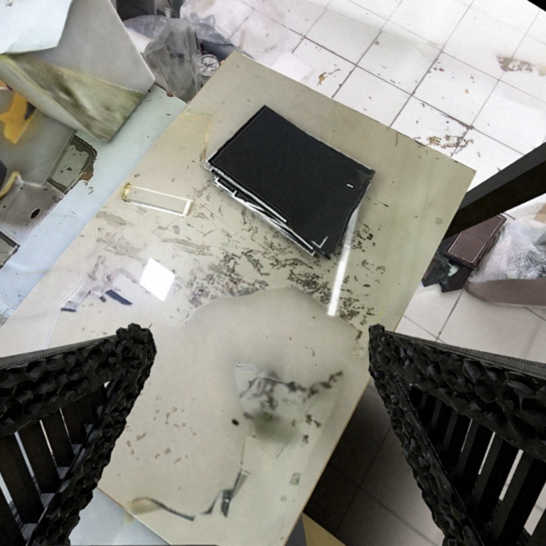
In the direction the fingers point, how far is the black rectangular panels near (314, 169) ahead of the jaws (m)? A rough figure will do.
0.13 m.
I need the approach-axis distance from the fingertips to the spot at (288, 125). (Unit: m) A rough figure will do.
0.15 m.
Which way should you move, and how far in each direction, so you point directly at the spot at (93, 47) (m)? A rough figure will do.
Left: 0.14 m, up: 0.18 m.
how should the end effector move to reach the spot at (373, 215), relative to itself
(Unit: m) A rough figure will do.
Right: 0.10 m, up: 0.05 m, forward: 0.12 m.
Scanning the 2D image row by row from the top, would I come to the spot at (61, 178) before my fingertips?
Yes.
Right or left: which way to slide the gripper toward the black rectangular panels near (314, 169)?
Right.
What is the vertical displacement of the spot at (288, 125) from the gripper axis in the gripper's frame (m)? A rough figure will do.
Up: 0.12 m.
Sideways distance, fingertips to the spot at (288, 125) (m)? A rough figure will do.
Right: 0.02 m.
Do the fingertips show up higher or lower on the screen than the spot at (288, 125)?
Lower.
